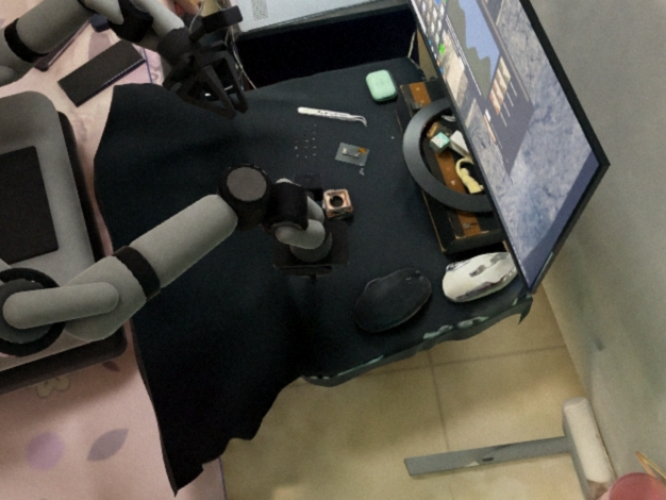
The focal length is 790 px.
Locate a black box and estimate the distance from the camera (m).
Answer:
(453, 237), 1.180 m

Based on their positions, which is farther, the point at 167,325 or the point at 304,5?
the point at 304,5

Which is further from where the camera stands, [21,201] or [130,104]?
[130,104]

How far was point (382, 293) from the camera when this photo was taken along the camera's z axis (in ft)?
3.787

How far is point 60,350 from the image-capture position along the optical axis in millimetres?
1210

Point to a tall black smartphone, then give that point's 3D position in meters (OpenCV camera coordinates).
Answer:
(78, 86), at (-0.504, -0.323, 1.584)

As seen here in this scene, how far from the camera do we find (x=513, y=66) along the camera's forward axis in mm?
916

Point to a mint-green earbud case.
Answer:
(384, 80)

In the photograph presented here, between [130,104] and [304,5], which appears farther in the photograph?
[130,104]

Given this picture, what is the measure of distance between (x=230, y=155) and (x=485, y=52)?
0.495m

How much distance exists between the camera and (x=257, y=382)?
1167 mm

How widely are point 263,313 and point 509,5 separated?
57.9 cm

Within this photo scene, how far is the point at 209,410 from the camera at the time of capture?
1149mm

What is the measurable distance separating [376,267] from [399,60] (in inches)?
15.97

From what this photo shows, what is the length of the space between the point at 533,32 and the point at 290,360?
0.583m

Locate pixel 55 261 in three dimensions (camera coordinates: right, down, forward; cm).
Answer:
(-42.2, 1.7, 121.7)

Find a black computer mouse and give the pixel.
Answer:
[393,306]

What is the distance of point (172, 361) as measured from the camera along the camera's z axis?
46.47 inches

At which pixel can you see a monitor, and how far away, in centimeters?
(522, 126), 92.9 centimeters

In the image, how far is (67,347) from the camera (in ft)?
3.962

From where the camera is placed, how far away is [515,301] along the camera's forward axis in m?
1.194

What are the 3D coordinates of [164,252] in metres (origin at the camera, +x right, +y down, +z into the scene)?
(-0.184, 0.003, 0.866)

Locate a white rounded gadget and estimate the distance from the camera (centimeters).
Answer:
(471,281), 116.9 centimeters
